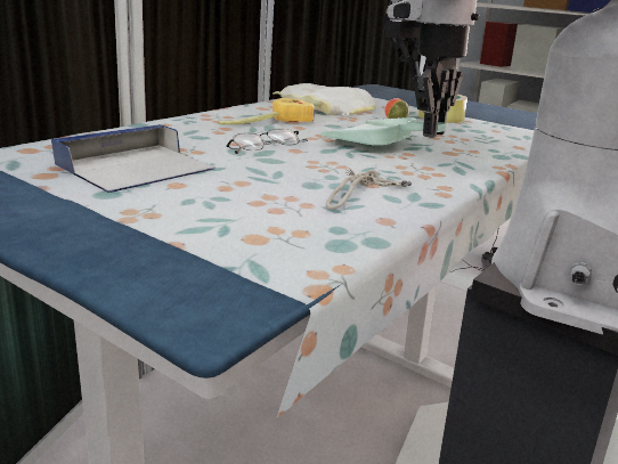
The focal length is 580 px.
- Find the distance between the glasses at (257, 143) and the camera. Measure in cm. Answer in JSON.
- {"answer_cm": 91.6}
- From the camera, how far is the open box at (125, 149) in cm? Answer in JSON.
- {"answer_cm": 86.4}
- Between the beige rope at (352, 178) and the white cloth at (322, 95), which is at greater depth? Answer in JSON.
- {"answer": "white cloth"}
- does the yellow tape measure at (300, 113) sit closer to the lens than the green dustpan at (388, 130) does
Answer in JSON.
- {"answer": false}
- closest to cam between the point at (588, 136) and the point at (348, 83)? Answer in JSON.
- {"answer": "point at (588, 136)"}
